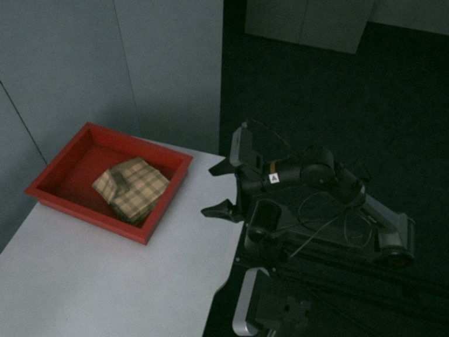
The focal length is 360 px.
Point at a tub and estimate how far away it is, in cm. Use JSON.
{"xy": [87, 165], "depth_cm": 114.9}
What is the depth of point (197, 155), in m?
1.196
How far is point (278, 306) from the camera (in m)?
0.446
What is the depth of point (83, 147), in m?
1.156
